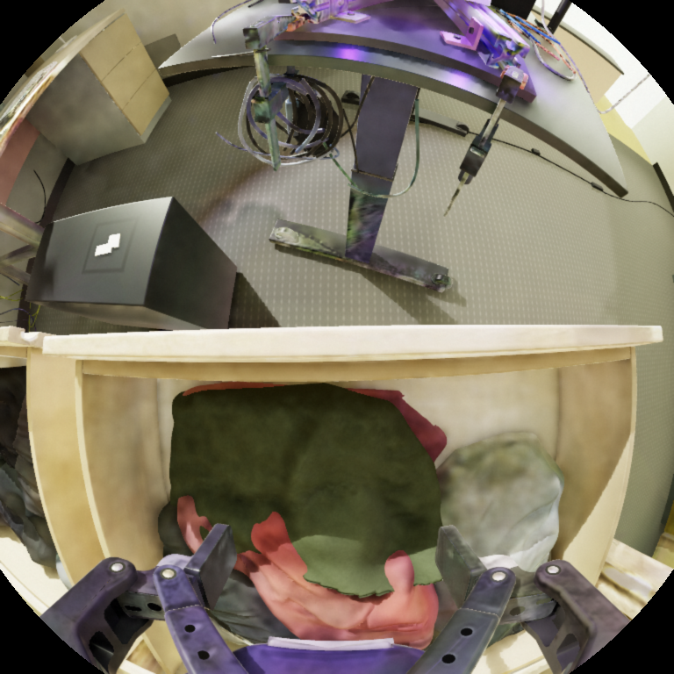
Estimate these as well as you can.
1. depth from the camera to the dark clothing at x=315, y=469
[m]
0.199 m
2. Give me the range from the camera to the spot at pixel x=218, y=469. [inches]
8.7 in
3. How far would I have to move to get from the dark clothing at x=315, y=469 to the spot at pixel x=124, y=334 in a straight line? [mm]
170 mm
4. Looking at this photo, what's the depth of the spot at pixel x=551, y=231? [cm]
96.1 cm
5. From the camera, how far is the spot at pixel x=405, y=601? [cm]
16.2 cm
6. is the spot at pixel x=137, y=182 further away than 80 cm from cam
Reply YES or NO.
YES
